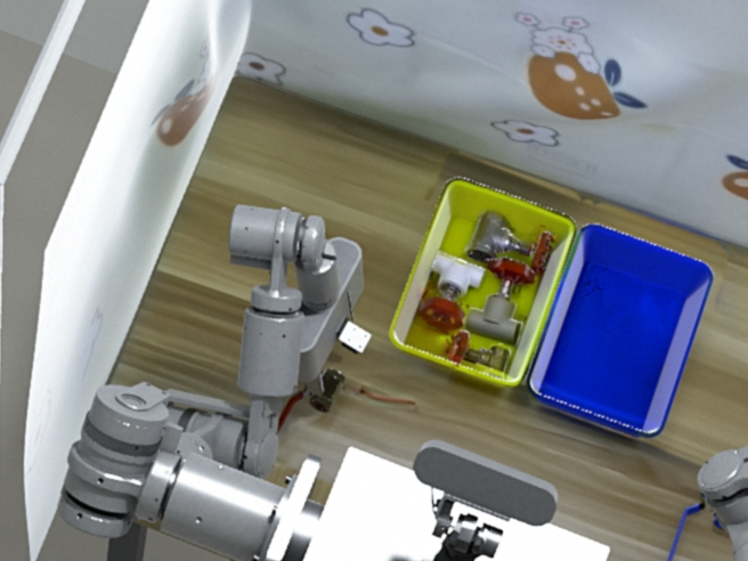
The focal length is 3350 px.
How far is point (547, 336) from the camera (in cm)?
425.2
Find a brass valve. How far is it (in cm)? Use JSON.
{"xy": [499, 350], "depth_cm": 427.7}
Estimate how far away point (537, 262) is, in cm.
430.9
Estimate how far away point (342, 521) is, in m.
3.61
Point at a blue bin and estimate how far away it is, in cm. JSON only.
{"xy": [628, 341], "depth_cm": 433.0}
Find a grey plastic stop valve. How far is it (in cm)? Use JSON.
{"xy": [499, 320], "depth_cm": 428.2}
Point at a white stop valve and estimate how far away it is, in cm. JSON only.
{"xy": [437, 307], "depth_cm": 426.4}
